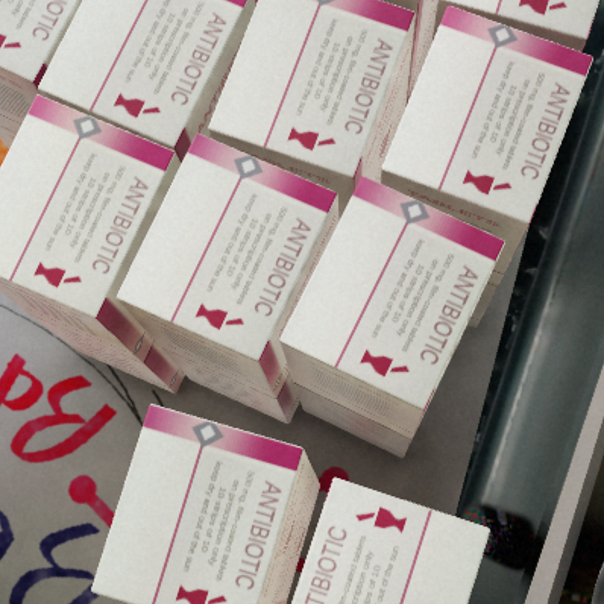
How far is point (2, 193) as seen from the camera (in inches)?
16.92

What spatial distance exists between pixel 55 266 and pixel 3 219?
0.027m

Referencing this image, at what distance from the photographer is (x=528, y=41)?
43.3 cm

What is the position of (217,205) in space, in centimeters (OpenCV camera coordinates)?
(-3.1, -3.5, 42.5)

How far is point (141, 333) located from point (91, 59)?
0.114 meters

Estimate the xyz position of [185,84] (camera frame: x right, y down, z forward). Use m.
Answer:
(-0.043, -0.081, 0.436)

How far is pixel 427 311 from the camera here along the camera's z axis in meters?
0.413

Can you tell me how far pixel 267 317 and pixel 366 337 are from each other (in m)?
0.036

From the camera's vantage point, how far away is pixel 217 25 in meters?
0.441

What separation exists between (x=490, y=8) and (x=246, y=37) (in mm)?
91

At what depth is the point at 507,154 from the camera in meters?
0.424

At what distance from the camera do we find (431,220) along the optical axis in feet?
1.378

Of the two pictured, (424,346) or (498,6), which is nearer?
(424,346)

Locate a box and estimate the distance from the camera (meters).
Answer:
(405, 257), 0.417 meters

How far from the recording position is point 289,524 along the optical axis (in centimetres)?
43.4

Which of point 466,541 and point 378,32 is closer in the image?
point 466,541

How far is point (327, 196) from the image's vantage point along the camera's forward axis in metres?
0.424
